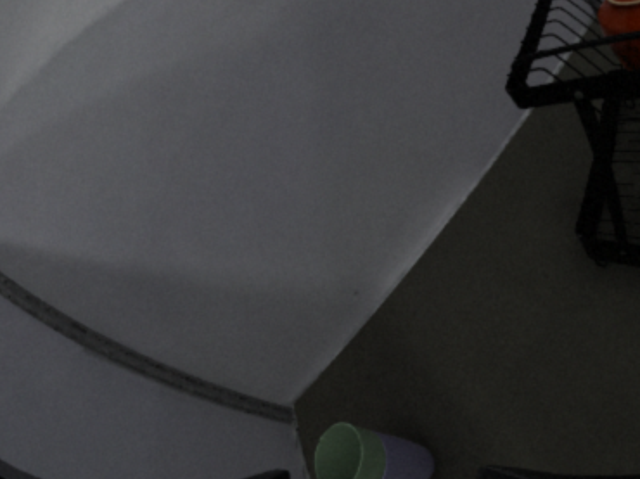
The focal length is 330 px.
Q: Where does the black dish rack at pixel <602, 85> sit relative to the end effector, in its frame, along all three axes (centimeters)?
A: right: 13.6, up: 14.2, forward: 10.0
Q: Where does the point at <639, 263> sit relative to the end effector, in its frame, along all three axes (centimeters)?
A: right: 27.4, up: 0.4, forward: 18.2
Q: Which way must you shift to be aligned with the light green cup at pixel <345, 466>: left or right?
A: left
Q: how far left-right is the purple cup at pixel <419, 462> relative to the hand
Answer in centimeters.
A: right: 5.7
Q: By how much should the gripper move forward to bring its tips level with the light green cup at pixel <345, 466> (centimeters)?
A: 20.1
Q: In this image, how far are the gripper's fingertips from the point at <495, 251> (centimeters)?
A: 43.0
Q: tcp to the purple cup at pixel <419, 462> along the approach axis, how far
Answer in centimeters.
A: 19.5
